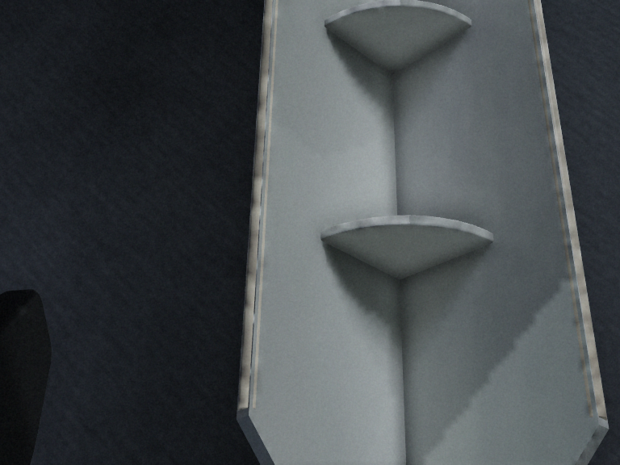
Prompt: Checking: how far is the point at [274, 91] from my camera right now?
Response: 0.129 meters.

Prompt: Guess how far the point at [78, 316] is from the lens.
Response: 0.175 meters.

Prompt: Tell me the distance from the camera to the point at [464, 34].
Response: 0.146 meters.

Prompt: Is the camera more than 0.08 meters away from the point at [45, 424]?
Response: Yep.

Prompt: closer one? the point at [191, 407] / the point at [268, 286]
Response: The point at [268, 286].

